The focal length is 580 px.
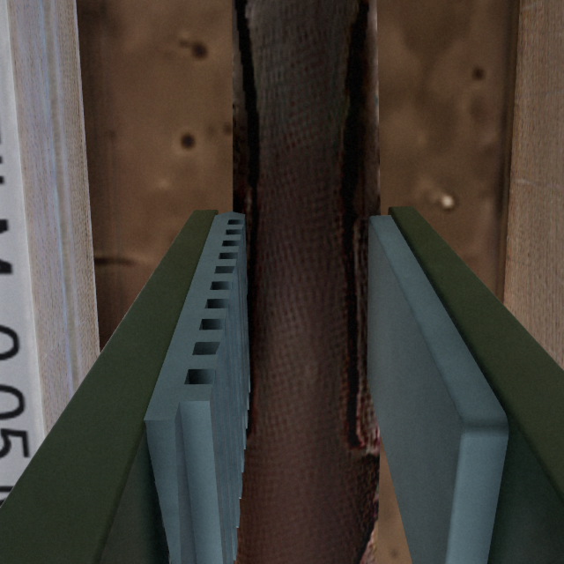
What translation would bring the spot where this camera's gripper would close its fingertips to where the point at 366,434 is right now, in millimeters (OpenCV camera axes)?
(9, 21, 1)

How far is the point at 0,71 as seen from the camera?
106 mm

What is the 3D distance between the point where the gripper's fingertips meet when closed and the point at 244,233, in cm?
1.3

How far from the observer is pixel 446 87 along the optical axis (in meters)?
0.160

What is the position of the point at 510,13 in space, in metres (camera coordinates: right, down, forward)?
(0.062, -0.072, 0.157)

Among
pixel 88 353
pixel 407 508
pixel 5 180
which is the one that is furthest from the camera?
pixel 88 353

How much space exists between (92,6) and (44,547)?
0.526ft

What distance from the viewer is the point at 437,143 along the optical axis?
0.534 ft

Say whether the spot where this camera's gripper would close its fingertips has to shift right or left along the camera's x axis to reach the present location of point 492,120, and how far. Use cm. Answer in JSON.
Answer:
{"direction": "right", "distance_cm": 5.5}

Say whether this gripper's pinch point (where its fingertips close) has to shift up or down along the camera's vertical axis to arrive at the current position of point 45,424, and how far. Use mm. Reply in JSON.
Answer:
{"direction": "down", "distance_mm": 28}

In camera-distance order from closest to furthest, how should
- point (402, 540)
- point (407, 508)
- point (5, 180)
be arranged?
1. point (407, 508)
2. point (5, 180)
3. point (402, 540)

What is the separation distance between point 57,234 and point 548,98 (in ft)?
0.392

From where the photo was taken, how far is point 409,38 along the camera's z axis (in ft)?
0.519

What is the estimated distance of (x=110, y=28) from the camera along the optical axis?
15.8cm

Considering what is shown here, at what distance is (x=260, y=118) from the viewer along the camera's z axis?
74mm

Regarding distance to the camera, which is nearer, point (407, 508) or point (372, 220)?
point (407, 508)

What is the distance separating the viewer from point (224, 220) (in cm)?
7.5

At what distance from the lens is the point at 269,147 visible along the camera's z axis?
0.074 m

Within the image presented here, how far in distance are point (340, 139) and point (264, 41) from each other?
15 mm

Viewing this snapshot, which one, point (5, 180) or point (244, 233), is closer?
point (244, 233)

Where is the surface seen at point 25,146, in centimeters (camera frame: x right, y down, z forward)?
(-4.9, -2.6, 11.2)

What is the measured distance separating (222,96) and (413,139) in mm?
54

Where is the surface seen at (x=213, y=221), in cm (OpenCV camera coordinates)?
(-0.9, -0.8, 7.5)

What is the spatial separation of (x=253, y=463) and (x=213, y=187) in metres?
0.098

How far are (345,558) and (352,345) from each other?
3.3 cm

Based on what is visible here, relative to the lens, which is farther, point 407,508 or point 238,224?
point 238,224

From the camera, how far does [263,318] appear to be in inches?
3.12
